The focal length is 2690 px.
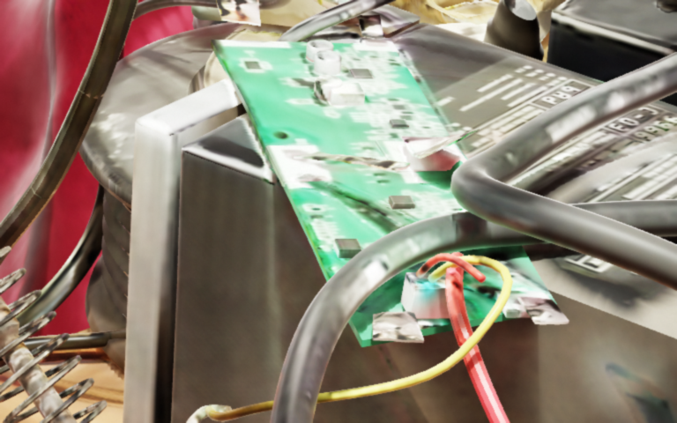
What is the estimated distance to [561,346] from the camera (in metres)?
0.572

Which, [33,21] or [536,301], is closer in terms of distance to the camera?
[536,301]

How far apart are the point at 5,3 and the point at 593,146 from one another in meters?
0.677

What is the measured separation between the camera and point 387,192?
598 mm

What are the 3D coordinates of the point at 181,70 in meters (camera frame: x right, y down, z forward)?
(-0.049, -0.044, 0.835)

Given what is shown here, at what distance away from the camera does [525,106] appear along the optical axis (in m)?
0.651

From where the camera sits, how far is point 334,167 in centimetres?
60.8

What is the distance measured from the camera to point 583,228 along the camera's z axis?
53.3 centimetres

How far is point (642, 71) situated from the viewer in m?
0.622

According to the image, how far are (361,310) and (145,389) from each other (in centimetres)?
12.2

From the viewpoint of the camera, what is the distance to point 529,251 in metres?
0.580

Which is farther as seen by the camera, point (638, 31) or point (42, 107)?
point (42, 107)

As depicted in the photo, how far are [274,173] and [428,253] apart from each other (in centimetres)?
6.8

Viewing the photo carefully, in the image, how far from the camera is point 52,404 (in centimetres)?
64.9

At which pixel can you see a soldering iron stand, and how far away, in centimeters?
(85, 383), 66.5 centimeters

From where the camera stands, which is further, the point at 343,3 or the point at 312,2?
the point at 312,2

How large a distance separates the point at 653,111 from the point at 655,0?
0.182ft

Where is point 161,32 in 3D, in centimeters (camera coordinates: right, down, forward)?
(-7.6, -7.8, 116.4)
